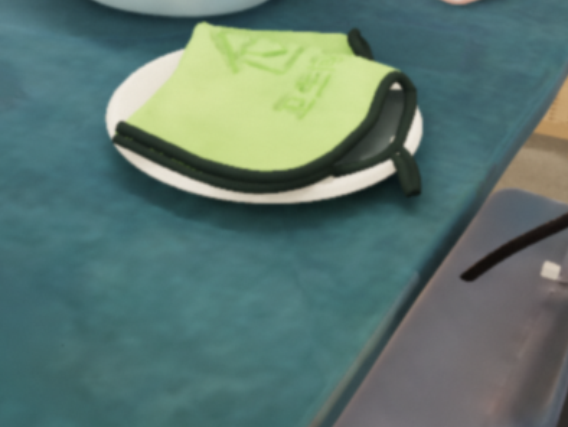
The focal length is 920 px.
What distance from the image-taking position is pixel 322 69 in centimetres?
62.0

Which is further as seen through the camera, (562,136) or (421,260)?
(562,136)

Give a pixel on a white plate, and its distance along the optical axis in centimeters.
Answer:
(330, 191), 53.3 centimeters

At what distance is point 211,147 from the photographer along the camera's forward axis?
55.7 cm

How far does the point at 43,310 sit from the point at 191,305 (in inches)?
2.90

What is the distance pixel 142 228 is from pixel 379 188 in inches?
5.86

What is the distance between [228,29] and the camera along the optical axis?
678mm

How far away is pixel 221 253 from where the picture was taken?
1.680ft

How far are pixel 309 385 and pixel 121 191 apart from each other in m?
0.190

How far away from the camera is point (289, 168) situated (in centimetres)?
53.0

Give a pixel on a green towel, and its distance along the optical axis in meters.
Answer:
(237,121), 0.590 meters

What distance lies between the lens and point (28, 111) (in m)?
0.628

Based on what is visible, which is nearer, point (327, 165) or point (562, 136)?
point (327, 165)

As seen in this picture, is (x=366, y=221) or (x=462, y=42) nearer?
(x=366, y=221)

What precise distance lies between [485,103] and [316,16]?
18.3 cm

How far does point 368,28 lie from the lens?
29.89 inches

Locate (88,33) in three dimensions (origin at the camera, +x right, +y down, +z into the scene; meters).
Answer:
(-0.153, -0.141, 0.728)

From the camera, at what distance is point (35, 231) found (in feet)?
1.712

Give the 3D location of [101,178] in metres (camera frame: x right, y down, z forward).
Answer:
(-0.112, -0.022, 0.567)
